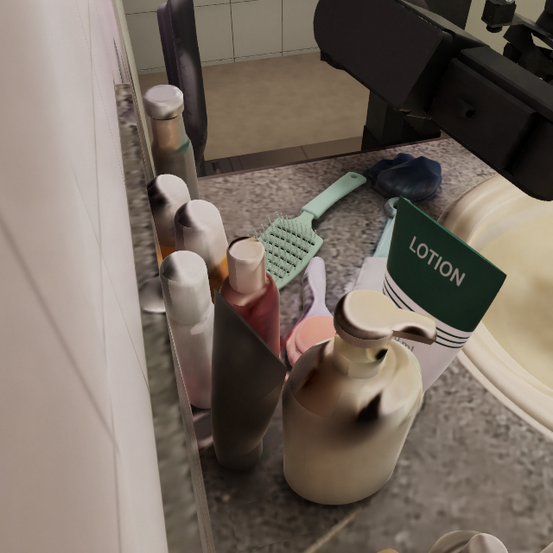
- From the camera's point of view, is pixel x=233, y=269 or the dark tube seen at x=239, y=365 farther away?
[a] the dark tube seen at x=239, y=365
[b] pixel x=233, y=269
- b
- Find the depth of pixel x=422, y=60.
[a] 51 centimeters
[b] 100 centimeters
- a
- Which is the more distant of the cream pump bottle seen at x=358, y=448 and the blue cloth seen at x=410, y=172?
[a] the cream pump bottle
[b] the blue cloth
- b
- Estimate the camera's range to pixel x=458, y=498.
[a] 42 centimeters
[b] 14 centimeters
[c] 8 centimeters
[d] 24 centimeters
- a
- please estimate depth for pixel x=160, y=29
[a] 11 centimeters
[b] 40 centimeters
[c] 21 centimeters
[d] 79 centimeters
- d
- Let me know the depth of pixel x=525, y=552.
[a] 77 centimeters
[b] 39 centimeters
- b
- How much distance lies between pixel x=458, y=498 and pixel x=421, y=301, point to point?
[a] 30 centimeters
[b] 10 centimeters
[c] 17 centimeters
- c
